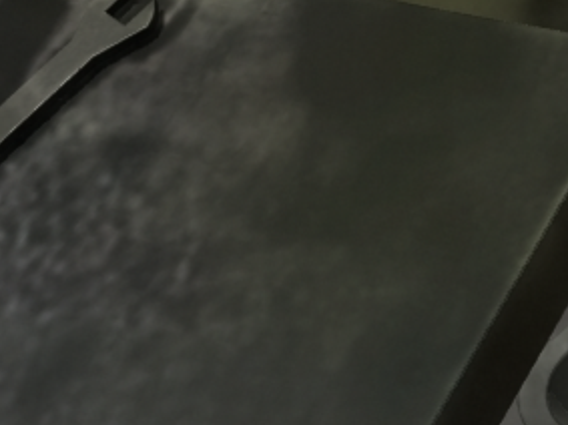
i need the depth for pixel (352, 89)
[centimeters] Roughly 59.5 cm.
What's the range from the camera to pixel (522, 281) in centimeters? Roughly 55.4 cm.
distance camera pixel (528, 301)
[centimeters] Roughly 55.7 cm.
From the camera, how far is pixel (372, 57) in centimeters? Roughly 59.9 cm.
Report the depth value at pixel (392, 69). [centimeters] Roughly 59.5 cm.
